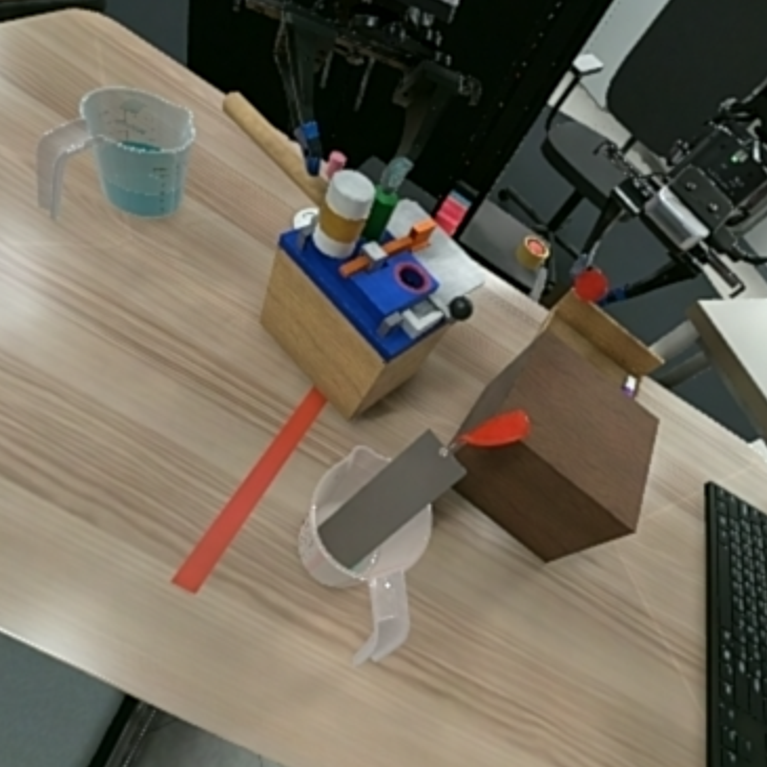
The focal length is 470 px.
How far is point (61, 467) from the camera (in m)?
0.35
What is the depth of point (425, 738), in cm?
35.8
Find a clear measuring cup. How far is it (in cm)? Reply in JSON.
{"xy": [148, 181], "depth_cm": 44.7}
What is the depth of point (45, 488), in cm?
33.6
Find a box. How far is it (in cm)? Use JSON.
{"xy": [354, 345], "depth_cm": 39.9}
